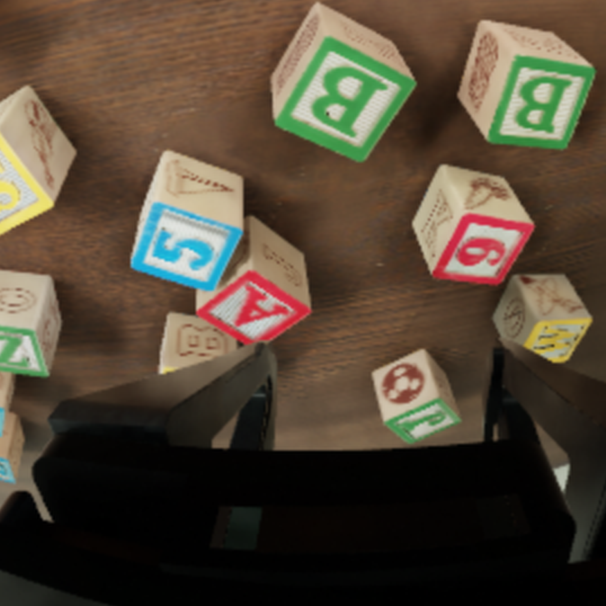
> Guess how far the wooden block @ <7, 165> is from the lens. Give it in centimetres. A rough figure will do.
Roughly 16 centimetres.
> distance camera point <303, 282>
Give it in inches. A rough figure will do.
Roughly 8 inches.
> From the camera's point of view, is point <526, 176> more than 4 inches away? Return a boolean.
True
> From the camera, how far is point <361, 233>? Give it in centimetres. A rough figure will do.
Roughly 22 centimetres.
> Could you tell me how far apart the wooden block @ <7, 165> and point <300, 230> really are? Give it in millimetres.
Roughly 109 millimetres.
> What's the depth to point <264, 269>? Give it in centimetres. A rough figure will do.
Roughly 20 centimetres.
